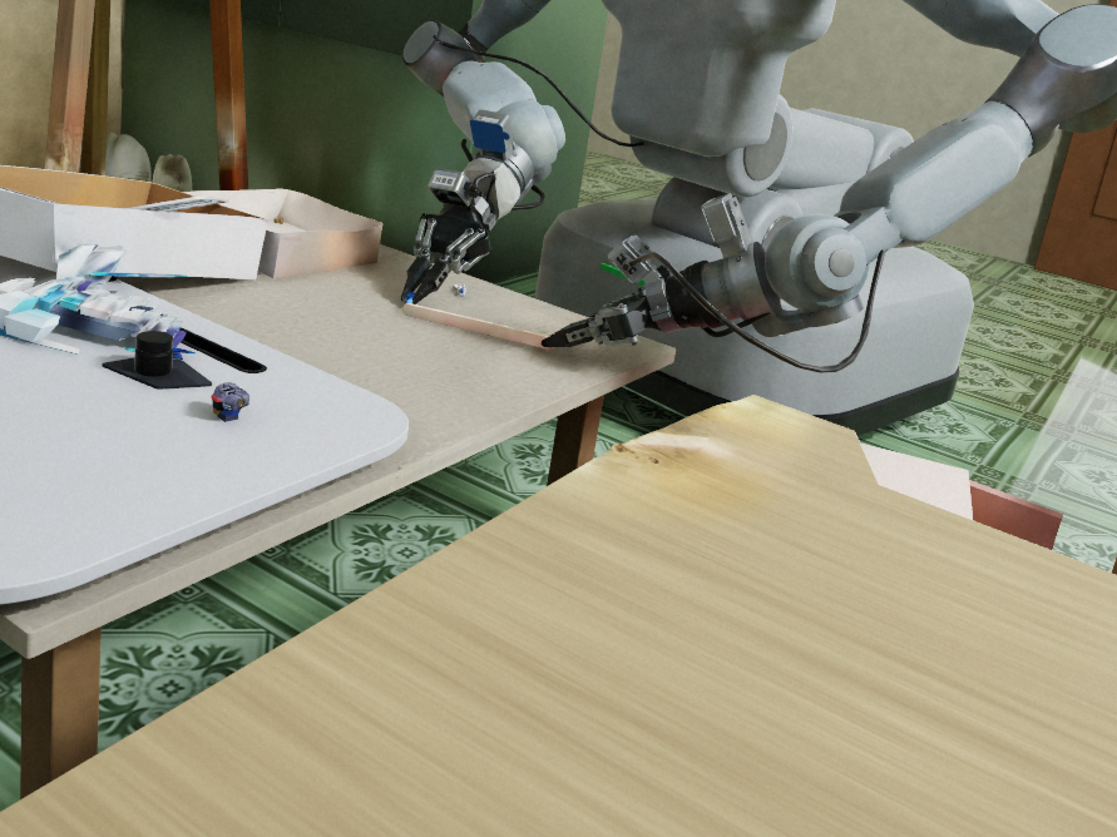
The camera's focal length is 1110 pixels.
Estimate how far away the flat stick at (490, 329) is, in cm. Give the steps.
Real size ≈ 16.6 cm
Endpoints: (402, 308), (541, 341)
Apparent size = √((541 - 402)² + (341 - 308)²) = 143 px
Distance = focal length · real size / apparent size = 1110 · 16.6 / 143 = 128.9 cm
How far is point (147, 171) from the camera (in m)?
2.481
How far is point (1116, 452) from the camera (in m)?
1.841
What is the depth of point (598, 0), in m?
2.261
